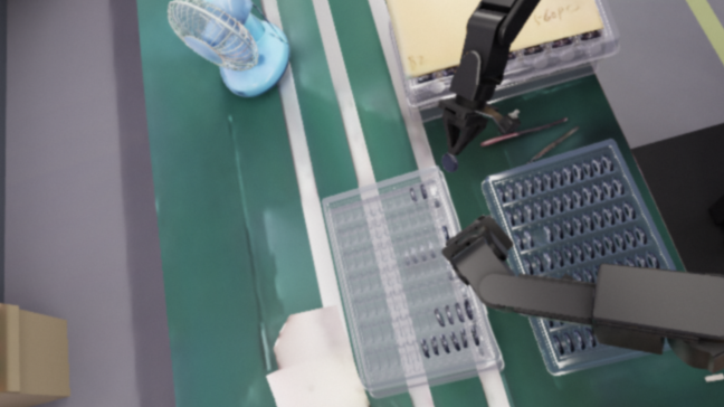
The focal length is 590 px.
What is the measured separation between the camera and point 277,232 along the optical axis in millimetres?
1422

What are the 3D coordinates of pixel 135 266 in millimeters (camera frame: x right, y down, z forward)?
(-923, 257, 2314)

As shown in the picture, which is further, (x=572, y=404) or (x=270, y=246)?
(x=270, y=246)

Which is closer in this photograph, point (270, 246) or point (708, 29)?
point (270, 246)

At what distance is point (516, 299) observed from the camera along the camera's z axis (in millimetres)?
872

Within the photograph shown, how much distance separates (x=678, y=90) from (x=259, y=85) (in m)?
1.449

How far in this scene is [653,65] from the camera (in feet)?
7.145

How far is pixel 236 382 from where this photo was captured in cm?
131.8

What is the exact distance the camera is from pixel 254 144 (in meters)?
1.516

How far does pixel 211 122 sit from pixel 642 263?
3.477 ft

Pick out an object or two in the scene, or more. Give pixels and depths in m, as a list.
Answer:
- blue desk fan [240, 60]: 1.416 m

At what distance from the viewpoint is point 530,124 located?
1.389m

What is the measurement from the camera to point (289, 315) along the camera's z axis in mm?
1346

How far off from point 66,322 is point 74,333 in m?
0.063

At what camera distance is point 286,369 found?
1.306 metres

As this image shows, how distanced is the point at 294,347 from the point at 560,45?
84.1 cm

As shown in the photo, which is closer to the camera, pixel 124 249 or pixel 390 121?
pixel 390 121

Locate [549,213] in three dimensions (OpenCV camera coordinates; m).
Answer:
(0.382, 0.020, 1.288)
